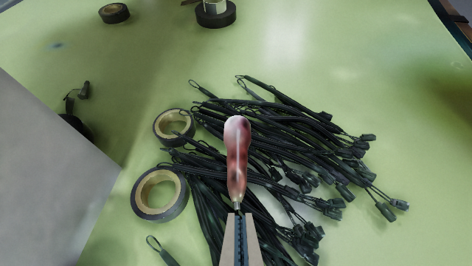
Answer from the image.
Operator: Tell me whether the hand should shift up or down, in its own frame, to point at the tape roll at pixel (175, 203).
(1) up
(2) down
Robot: 2
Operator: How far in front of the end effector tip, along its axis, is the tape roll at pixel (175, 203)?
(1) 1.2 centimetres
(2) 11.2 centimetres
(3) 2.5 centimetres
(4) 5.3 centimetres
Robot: 4
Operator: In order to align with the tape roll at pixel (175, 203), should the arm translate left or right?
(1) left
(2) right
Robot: 1
